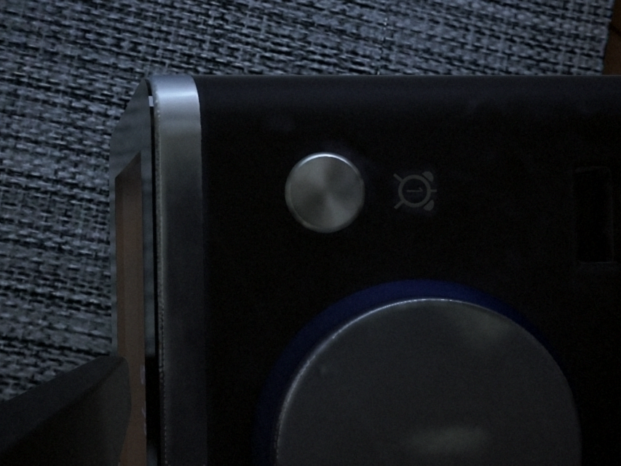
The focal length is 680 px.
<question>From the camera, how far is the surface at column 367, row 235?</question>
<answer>8.7 centimetres</answer>
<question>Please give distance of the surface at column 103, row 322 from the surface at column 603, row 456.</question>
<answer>11.5 centimetres</answer>
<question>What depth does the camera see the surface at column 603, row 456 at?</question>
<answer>9.0 centimetres</answer>
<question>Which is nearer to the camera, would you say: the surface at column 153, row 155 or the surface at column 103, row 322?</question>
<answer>The surface at column 153, row 155</answer>
